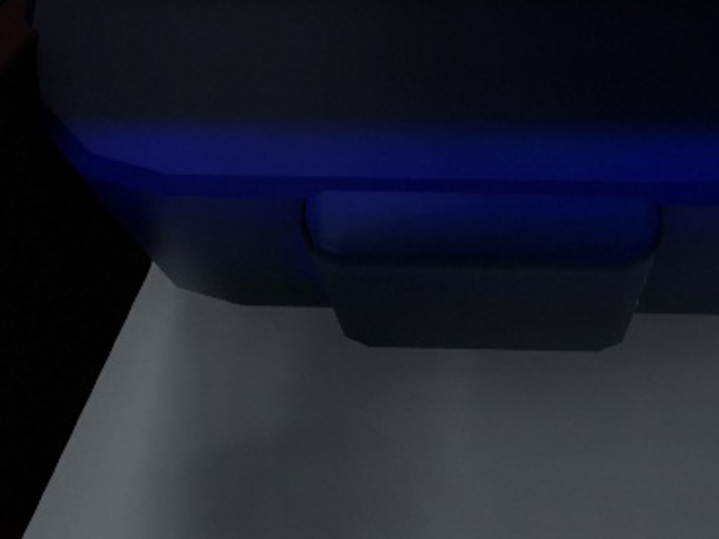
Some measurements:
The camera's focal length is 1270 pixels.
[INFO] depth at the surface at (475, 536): 9.3 cm.
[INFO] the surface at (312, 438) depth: 9.6 cm.
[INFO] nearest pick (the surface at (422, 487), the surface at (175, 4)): The surface at (175, 4).
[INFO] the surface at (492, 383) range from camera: 9.6 cm.
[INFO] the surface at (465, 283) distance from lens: 6.0 cm.
